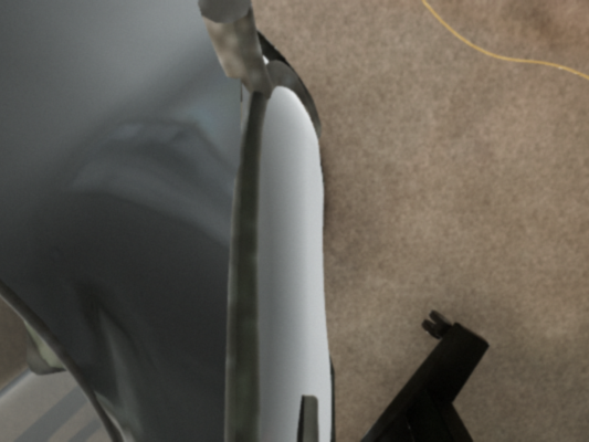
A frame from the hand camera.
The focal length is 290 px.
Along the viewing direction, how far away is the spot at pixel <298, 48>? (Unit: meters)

It's 0.552 m away.

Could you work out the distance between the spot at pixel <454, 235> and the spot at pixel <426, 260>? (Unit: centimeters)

Around 7.9 cm.

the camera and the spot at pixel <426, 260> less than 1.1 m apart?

yes

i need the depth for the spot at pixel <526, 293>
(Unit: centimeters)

Roughly 61.8 cm from the viewpoint.

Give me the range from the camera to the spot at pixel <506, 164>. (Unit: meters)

I'd estimate 0.566 m.

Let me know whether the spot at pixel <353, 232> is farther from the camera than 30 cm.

yes

